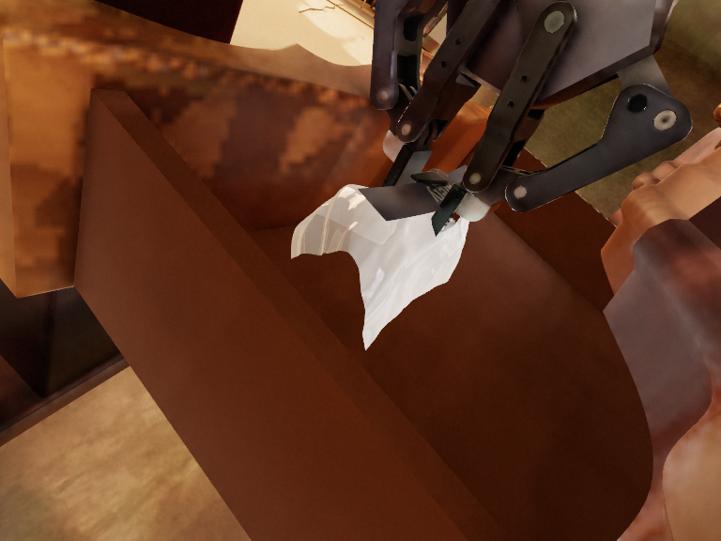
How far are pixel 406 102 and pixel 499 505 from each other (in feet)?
0.60

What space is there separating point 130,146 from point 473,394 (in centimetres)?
18.8

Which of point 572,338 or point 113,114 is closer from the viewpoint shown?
point 113,114

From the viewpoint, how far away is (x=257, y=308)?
3.13 inches

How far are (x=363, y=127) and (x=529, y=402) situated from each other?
0.18m

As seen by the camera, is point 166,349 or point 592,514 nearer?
point 166,349

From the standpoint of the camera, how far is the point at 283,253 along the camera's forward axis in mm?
197

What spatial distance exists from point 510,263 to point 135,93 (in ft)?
1.07

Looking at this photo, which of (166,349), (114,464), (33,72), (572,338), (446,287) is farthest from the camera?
(114,464)

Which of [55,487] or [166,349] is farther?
[55,487]

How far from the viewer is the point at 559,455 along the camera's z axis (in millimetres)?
207

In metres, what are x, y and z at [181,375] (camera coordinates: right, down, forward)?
(-0.051, 0.030, 0.108)

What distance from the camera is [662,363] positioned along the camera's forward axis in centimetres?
10.5

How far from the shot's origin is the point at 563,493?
18.9 cm

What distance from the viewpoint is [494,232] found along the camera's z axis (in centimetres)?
38.7

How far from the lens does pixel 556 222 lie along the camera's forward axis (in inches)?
15.63

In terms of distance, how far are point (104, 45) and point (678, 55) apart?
0.49m

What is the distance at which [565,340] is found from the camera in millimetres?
307

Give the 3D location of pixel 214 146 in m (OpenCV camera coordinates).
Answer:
(-0.051, -0.043, 0.133)

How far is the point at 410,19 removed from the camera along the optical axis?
0.568 ft

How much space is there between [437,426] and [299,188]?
5.22 inches

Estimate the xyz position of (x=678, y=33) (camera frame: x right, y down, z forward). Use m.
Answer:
(0.303, -0.226, 0.359)

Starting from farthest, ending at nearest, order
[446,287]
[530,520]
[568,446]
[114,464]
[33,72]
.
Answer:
1. [114,464]
2. [446,287]
3. [568,446]
4. [530,520]
5. [33,72]
